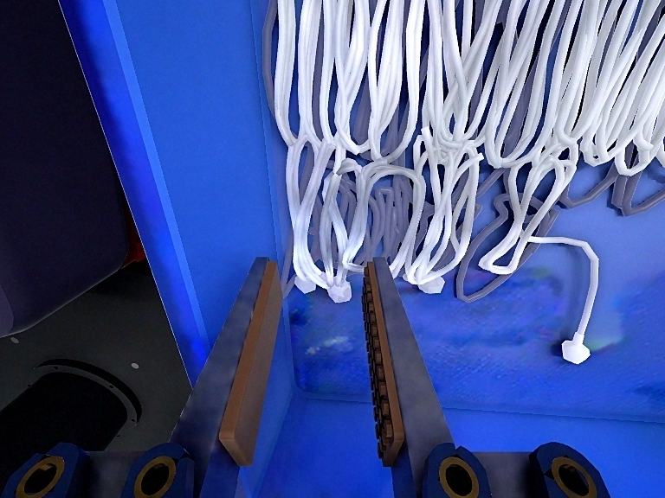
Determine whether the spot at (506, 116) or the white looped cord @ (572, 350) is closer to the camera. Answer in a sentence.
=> Comparing how far the spot at (506, 116) and the white looped cord @ (572, 350) are from the camera, the nearer is the spot at (506, 116).
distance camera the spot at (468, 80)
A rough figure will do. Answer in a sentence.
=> In camera coordinates, the spot at (468, 80) has a depth of 13cm.
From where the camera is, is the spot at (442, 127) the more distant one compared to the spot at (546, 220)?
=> No
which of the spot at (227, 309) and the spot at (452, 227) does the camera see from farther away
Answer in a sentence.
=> Of the spot at (227, 309) and the spot at (452, 227), the one sitting further away is the spot at (452, 227).
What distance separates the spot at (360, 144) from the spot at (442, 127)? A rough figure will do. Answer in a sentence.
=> From the spot at (360, 144) to the spot at (442, 127) it is 4cm.
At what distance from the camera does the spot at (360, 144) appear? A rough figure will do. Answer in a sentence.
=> Seen from the camera, the spot at (360, 144) lies at a depth of 15cm.
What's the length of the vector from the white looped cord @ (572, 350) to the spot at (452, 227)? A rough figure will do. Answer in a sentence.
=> Between the white looped cord @ (572, 350) and the spot at (452, 227), the distance is 13cm.
